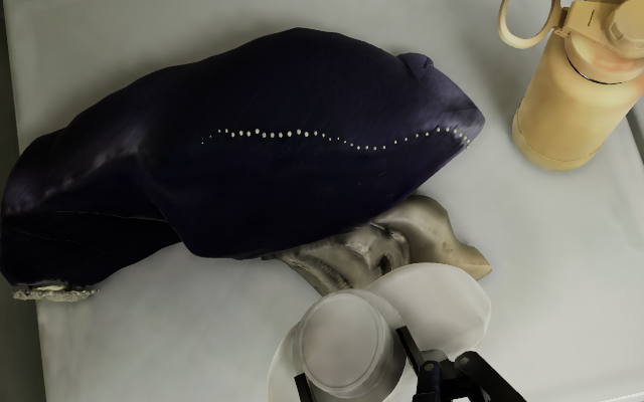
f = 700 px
does the spot at (185, 175) exceed 2000 mm in distance from the camera
Write 1 for yes and 0 for no. 0
does the spot at (76, 215) exceed 500 mm in distance from the camera
Write 1 for yes and 0 for no. 1
does the spot at (309, 197) exceed 1300 mm in distance from the camera
Write 1 for yes and 0 for no. 0
does the spot at (295, 395) exceed 1000 mm in distance from the camera
Write 1 for yes and 0 for no. 0
does the spot at (454, 125) exceed 300 mm in distance from the camera
Write 1 for yes and 0 for no. 1
does the spot at (339, 63) exceed 1200 mm in distance from the camera
Write 1 for yes and 0 for no. 0
camera to the spot at (566, 14) distance pls
Give it in millimeters. Answer in a sentence. The depth at the spot at (566, 14) is 556 mm.
